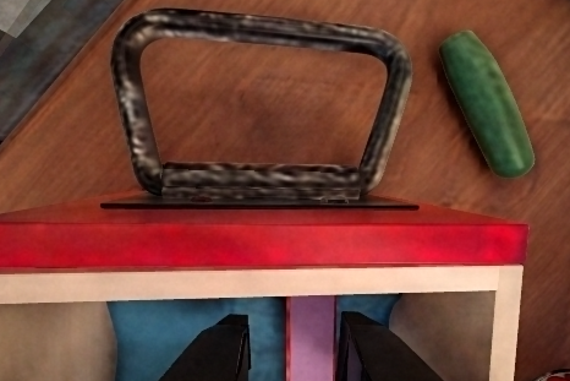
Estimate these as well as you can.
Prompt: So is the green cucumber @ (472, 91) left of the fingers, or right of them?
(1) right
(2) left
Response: (1) right

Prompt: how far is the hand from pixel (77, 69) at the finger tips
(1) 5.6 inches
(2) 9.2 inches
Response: (1) 5.6 inches

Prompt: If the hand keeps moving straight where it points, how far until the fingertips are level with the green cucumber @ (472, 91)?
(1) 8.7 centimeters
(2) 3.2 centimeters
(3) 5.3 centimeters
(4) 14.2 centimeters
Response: (3) 5.3 centimeters

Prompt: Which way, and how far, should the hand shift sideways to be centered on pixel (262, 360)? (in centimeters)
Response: 1.1 centimeters to the left

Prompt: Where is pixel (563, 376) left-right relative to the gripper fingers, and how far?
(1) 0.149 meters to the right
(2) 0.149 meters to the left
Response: (1) 0.149 meters to the right

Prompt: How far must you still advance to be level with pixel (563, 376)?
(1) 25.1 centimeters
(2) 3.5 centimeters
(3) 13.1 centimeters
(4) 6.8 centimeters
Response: (4) 6.8 centimeters

